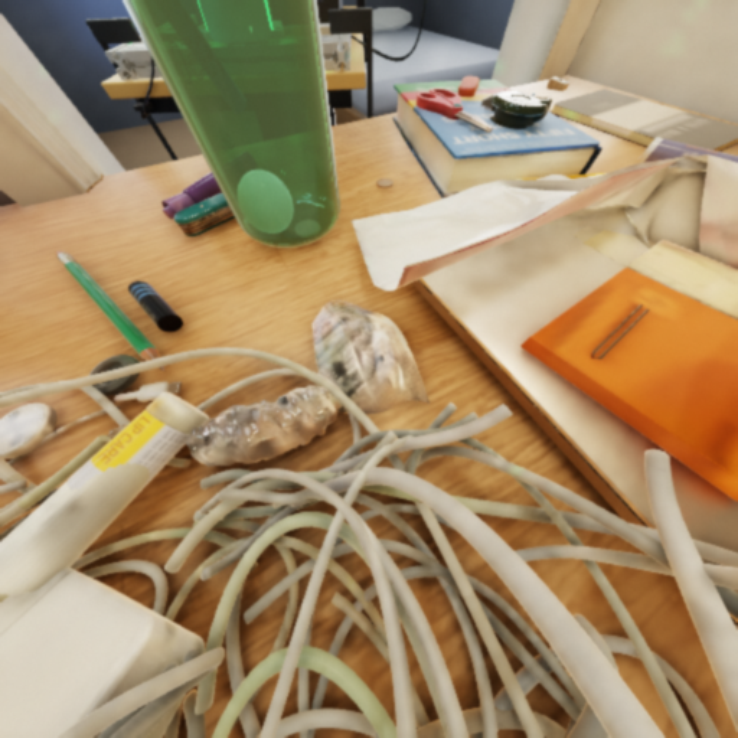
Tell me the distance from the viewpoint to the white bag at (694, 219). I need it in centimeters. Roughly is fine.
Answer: 15 centimeters.
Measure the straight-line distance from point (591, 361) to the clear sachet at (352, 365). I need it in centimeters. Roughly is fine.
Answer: 12 centimeters.
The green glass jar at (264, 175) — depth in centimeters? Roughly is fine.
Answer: 14 centimeters.
